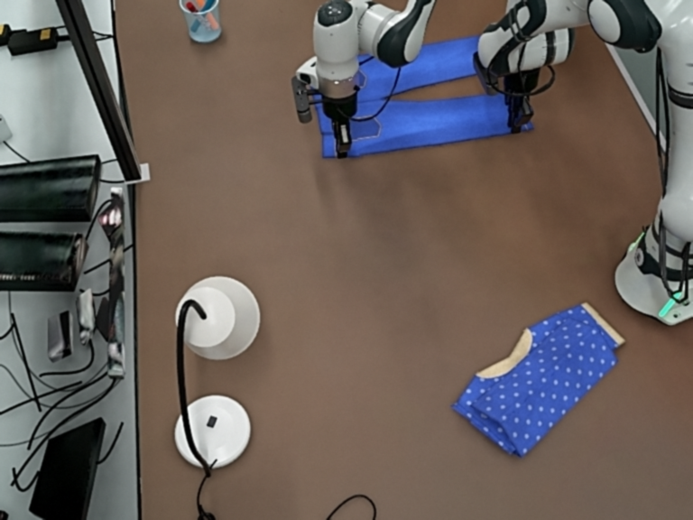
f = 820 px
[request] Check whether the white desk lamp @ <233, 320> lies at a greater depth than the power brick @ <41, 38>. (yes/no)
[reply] no
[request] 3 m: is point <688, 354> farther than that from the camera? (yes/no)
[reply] no
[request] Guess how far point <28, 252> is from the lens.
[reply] It's about 1.65 m away.
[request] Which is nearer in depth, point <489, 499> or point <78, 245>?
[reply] It looks like point <489, 499> is nearer.
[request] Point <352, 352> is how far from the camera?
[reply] Estimated at 1.57 m.
